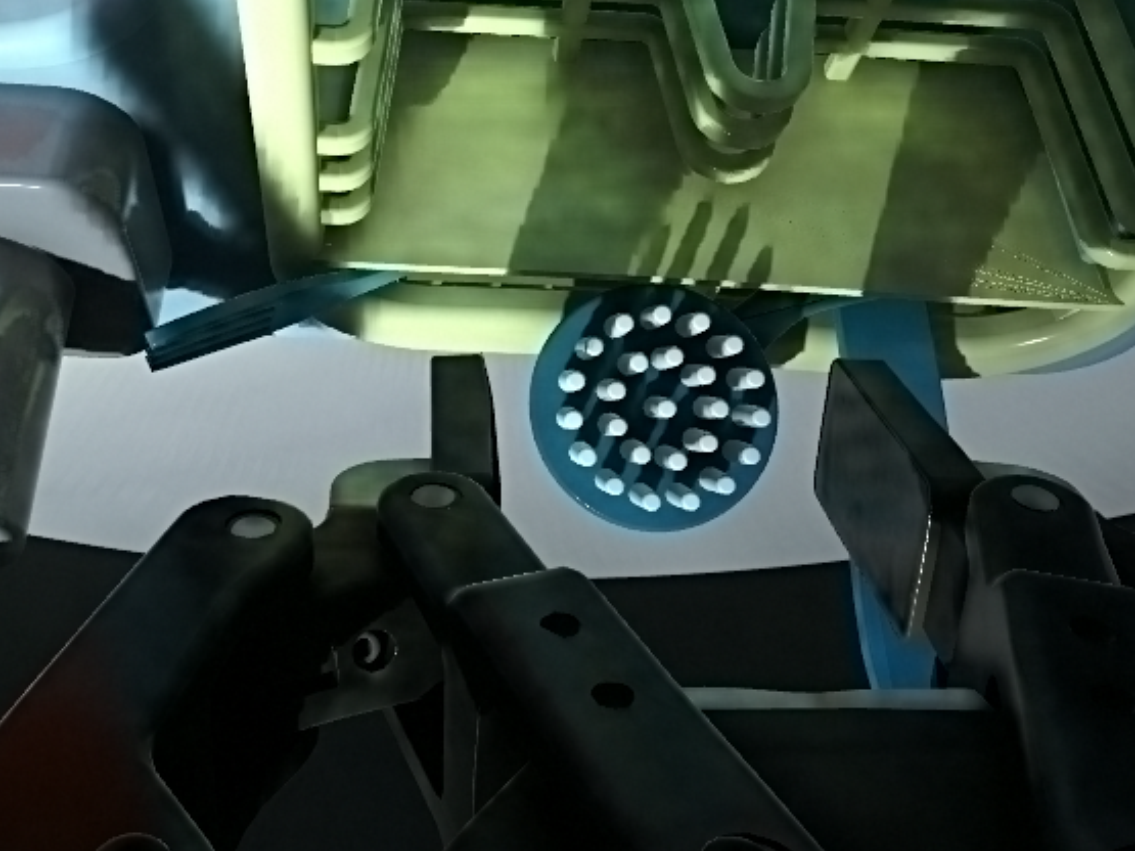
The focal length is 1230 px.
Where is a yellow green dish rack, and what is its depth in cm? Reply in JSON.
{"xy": [475, 197], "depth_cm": 19.6}
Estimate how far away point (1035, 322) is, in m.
0.205
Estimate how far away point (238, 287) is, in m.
0.210
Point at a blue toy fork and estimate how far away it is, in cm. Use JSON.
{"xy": [289, 299], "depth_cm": 18.5}
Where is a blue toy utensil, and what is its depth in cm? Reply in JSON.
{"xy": [655, 412], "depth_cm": 18.4}
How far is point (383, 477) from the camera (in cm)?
14.0
